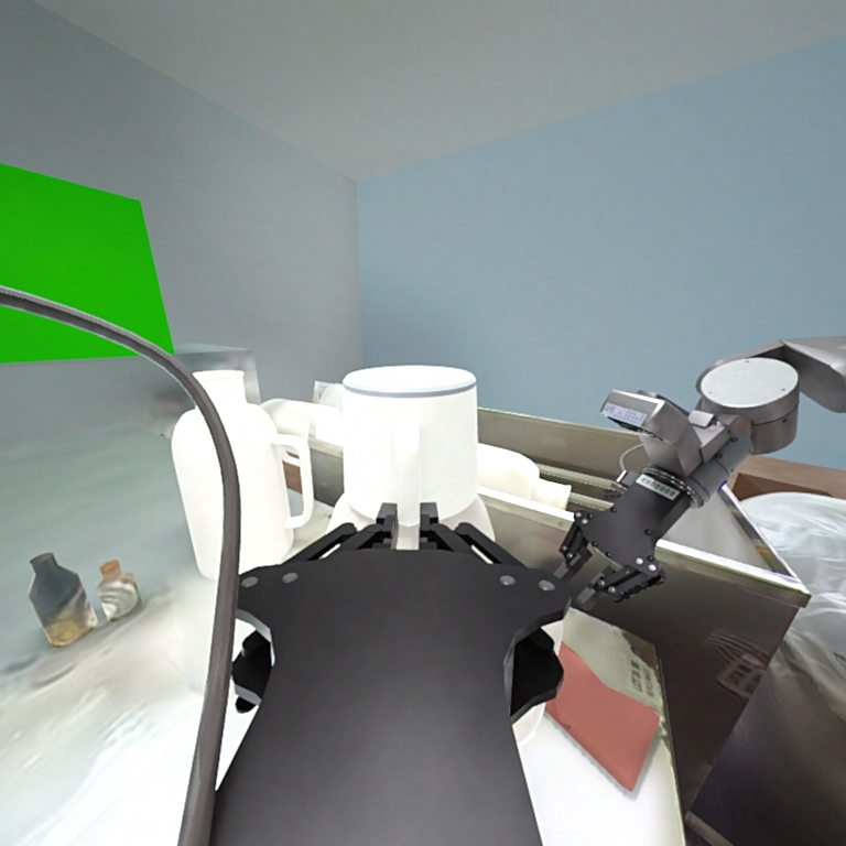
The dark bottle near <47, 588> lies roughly forty-three centimetres from the fingertips.
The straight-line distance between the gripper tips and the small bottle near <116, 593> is forty-three centimetres.
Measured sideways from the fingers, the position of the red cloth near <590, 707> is sixteen centimetres right.
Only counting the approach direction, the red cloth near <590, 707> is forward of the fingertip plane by nine centimetres.
